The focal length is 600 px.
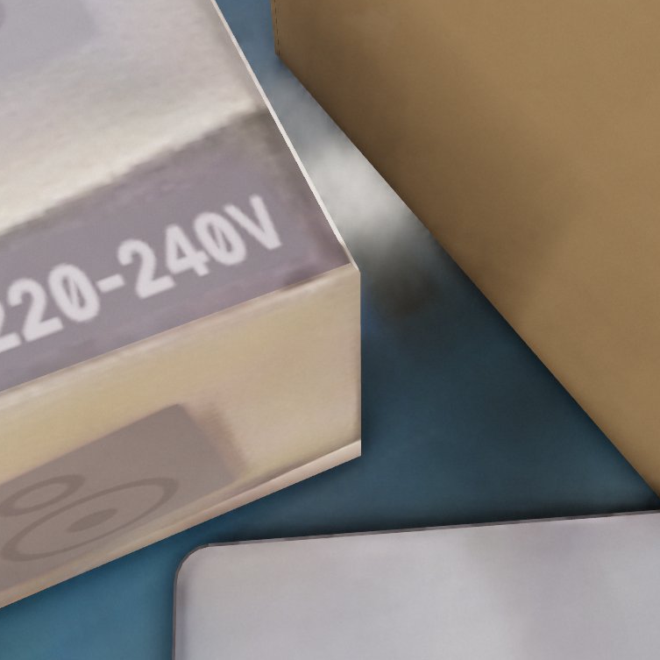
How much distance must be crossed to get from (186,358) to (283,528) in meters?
0.12

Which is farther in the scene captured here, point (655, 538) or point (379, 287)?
point (379, 287)

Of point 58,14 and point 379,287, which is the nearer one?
point 58,14

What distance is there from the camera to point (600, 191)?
17.5cm

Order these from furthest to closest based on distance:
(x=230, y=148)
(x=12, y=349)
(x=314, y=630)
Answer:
1. (x=314, y=630)
2. (x=230, y=148)
3. (x=12, y=349)

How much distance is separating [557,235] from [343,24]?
0.13 meters

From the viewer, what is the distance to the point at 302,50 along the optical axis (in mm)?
291

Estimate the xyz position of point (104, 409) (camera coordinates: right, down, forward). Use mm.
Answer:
(-44, 16, 117)

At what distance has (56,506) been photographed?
147 mm

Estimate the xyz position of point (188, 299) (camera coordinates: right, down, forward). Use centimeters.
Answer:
(-2.6, -0.6, 10.8)

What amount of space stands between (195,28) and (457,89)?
0.332 ft

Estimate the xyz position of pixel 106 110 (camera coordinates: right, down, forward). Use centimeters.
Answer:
(-4.8, -4.7, 12.8)

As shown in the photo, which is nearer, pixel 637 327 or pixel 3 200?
pixel 3 200

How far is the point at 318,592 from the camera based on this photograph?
0.616ft

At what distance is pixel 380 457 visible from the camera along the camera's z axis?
0.23 m

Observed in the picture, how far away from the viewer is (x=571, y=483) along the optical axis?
0.743ft

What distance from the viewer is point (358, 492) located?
0.731ft

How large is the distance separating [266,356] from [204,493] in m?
0.08

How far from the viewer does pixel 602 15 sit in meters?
0.15

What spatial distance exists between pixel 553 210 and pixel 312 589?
0.14 meters

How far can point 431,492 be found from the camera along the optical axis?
22.4 cm

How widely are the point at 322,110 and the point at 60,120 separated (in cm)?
19.8

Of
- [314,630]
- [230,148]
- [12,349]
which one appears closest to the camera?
[12,349]
